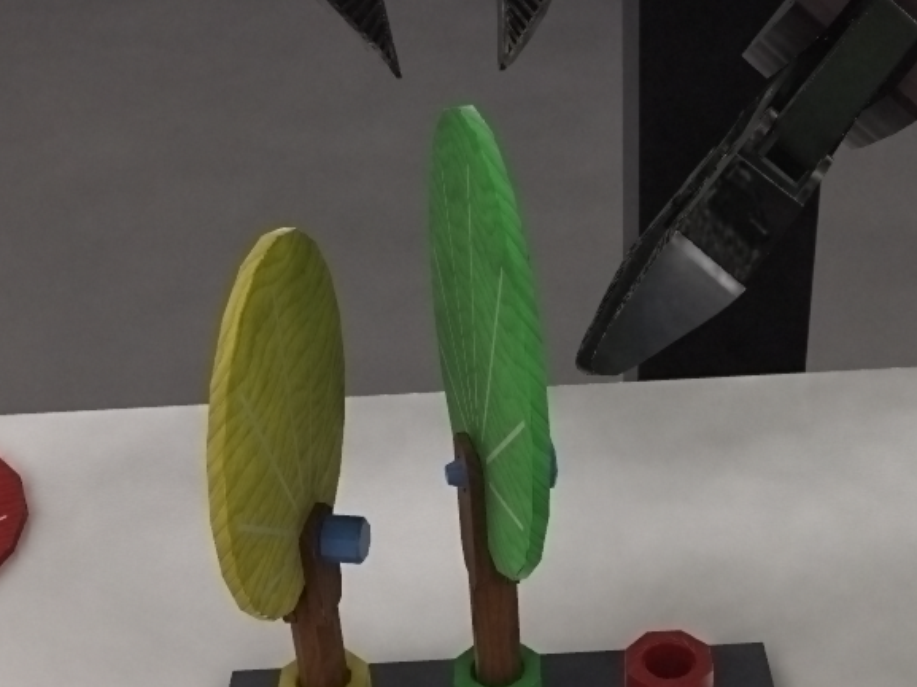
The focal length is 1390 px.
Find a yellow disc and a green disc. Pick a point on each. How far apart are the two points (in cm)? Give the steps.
Yellow disc: pixel (301, 347), depth ≈ 45.2 cm
Green disc: pixel (471, 256), depth ≈ 42.4 cm
Offset in the image plane ≈ 6.4 cm
Depth offset = 45.2 - 42.4 = 2.8 cm
Total distance = √(offset in the image plane² + depth offset²) = √(6.4² + 2.8²) = 7.0 cm
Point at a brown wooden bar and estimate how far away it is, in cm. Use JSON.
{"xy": [490, 670], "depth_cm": 50.5}
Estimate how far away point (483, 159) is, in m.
0.386
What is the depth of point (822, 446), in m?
0.722
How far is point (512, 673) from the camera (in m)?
0.508
